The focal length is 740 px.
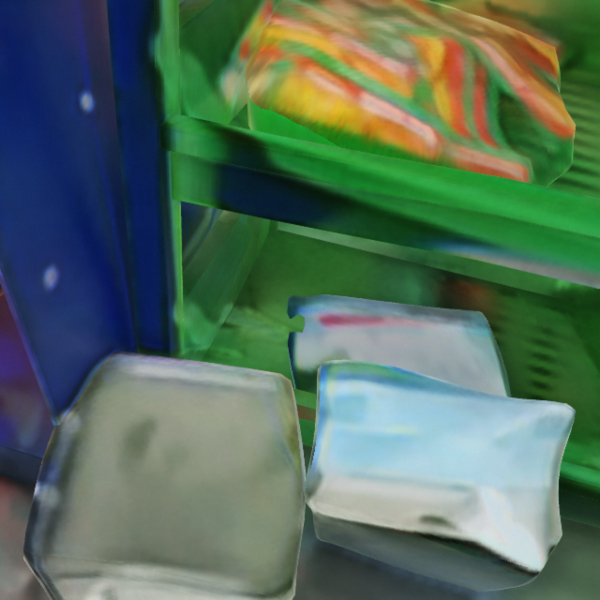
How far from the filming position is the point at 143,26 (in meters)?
0.24

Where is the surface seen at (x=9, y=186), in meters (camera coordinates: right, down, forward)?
(-0.096, -0.038, 0.245)

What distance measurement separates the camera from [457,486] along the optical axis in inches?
12.04

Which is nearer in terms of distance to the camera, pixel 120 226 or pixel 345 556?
pixel 120 226

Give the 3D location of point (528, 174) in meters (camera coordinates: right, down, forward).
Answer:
(0.089, -0.049, 0.290)

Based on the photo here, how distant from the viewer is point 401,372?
30.4 cm

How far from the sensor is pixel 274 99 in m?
0.28

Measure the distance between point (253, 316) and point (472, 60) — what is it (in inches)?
7.80

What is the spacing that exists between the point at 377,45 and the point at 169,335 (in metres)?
0.16

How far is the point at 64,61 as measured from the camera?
257mm

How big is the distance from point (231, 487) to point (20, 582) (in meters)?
0.12

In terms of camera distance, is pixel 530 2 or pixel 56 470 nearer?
pixel 56 470

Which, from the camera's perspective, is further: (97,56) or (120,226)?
(120,226)

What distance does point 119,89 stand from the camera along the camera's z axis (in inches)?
10.27

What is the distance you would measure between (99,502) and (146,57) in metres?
0.17

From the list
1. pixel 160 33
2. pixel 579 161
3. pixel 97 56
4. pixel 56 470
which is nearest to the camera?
pixel 160 33

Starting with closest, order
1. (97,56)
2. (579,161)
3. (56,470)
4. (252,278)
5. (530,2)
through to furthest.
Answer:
(97,56), (56,470), (579,161), (530,2), (252,278)

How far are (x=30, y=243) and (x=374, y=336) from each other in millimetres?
219

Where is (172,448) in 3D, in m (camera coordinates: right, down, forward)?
(-0.054, 0.063, 0.315)

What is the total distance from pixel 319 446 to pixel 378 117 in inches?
5.15

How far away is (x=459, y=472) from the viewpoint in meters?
0.30

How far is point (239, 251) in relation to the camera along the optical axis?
42.7 cm

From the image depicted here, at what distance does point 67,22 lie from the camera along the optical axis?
25.3 cm
